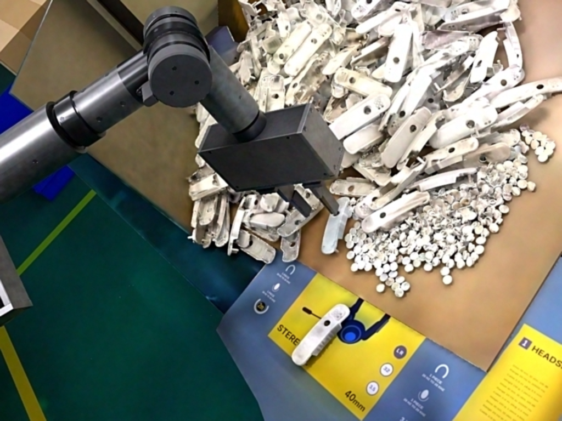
Question: Does the off-white plastic casing located at (433, 161) lie farther from the camera than the point at (49, 319)?
Answer: no

Question: the depth at the white elongated plastic casing located at (330, 247)? I need it in centimetres.
Answer: approximately 82.8cm

Question: what depth is the point at (127, 182) at
I need it in centimetres.
Answer: approximately 91.6cm

Question: Let me know the depth of the point at (157, 394). I need it in centimetres.
Answer: approximately 193.8cm

Question: Determine the distance from the white elongated plastic casing located at (330, 247) to the off-white plastic casing located at (433, 161). I need it in centimetres.
Answer: approximately 17.1cm

Question: Say the depth of the point at (139, 208). I need it in centimetres.
Answer: approximately 115.7cm

Question: How far off is the point at (537, 244) from whoever took this picture? I need it in centimetres.
Answer: approximately 69.1cm

Question: is the point at (121, 291) behind the point at (259, 197) depth-wise
Answer: yes

